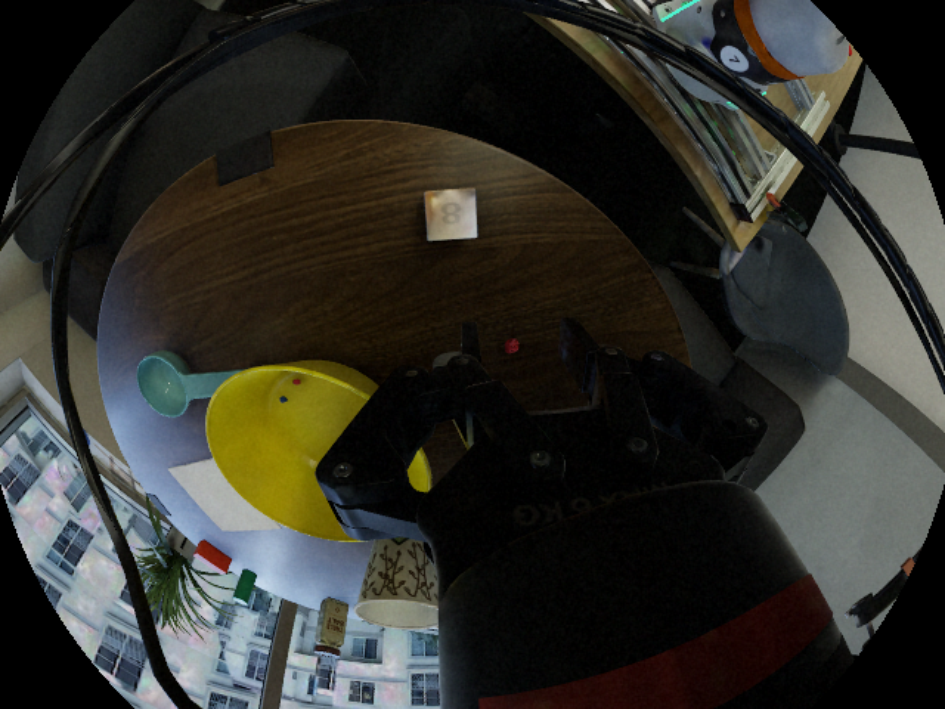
[request] how much left or right till im lined up with the block near (454, 213)
[A] 0.031 m to the right [B] 0.031 m to the left
[reply] B
[request] how much left or right till im lined up with point (143, 278)
[A] 0.311 m to the left [B] 0.311 m to the right
[reply] A
[request] how much left or right till im lined up with point (273, 544)
[A] 0.297 m to the left [B] 0.297 m to the right
[reply] A
